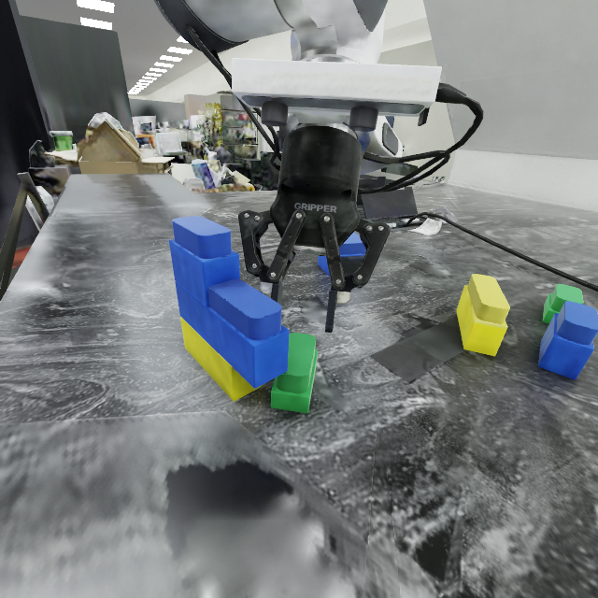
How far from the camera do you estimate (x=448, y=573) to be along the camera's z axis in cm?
16.6

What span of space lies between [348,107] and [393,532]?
0.274 m

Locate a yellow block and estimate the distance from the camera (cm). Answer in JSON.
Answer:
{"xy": [200, 351], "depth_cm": 28.8}

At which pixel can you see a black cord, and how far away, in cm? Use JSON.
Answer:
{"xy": [578, 280], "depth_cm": 50.8}

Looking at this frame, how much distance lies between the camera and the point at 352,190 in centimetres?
27.7

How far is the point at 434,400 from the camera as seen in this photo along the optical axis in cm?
27.5

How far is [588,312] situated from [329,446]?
0.297 m

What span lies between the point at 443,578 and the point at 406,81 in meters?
0.283

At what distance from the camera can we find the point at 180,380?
0.920ft

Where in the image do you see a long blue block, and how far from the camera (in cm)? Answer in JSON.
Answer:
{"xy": [258, 339], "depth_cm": 21.0}

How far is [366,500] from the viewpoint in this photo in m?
0.197

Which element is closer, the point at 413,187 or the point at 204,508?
the point at 204,508

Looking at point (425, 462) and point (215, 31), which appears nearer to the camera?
point (425, 462)

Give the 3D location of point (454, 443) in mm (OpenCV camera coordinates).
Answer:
(118, 109, 237)

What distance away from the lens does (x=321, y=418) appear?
252mm

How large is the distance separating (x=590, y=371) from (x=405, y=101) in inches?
12.98

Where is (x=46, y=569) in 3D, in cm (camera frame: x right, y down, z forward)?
(-12.8, 13.7, 15.8)

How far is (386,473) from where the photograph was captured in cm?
21.3

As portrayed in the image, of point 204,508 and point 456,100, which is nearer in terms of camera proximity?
point 204,508

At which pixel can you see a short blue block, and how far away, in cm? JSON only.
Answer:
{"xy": [192, 267], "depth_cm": 24.5}

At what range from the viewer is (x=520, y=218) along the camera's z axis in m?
0.976
